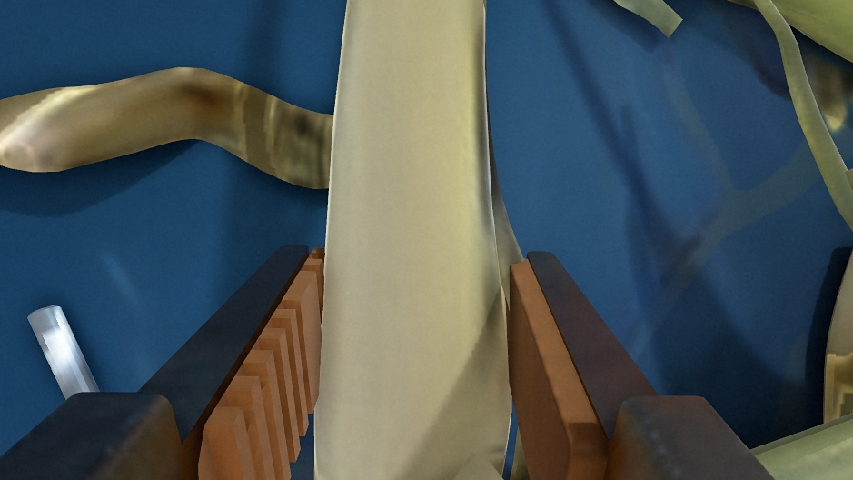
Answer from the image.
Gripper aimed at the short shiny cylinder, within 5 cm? No.
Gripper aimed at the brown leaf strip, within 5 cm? No.
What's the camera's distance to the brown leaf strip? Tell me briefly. The brown leaf strip sits about 11.4 cm away.
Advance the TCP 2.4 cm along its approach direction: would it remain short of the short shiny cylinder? Yes.
